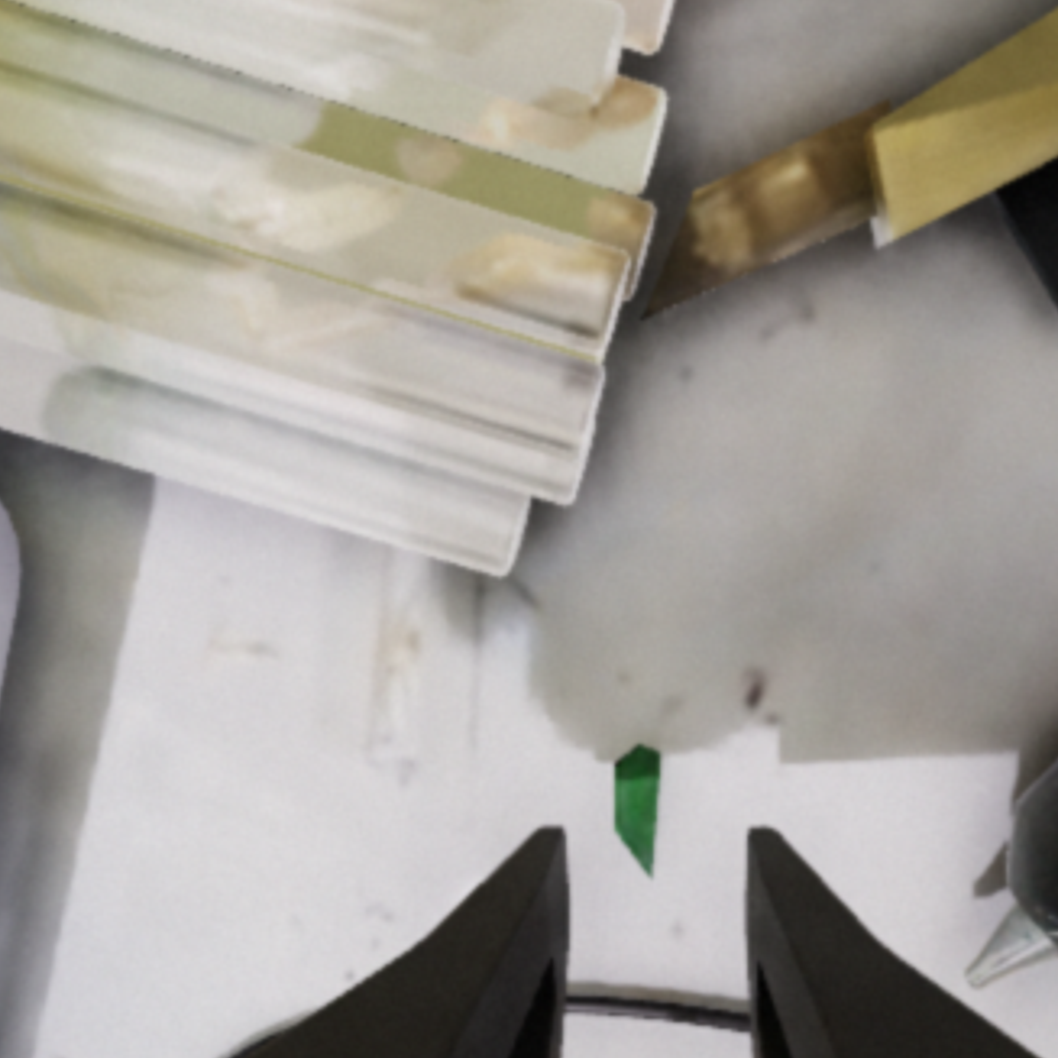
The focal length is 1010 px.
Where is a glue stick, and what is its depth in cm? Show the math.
Location: (14, 98)
Edges: (37, 184), (70, 78)
Size in pixels = √((70 − 37)² + (184 − 78)²) = 111 px
Physical size ≈ 1.1 cm
Distance from the camera = focal length × physical size ÷ size in pixels = 1010 × 1.1 ÷ 111 = 10.0 cm
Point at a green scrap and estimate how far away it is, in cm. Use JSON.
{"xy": [635, 768], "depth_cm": 13.2}
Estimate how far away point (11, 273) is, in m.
0.101
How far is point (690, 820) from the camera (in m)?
0.136
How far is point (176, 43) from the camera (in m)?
0.106
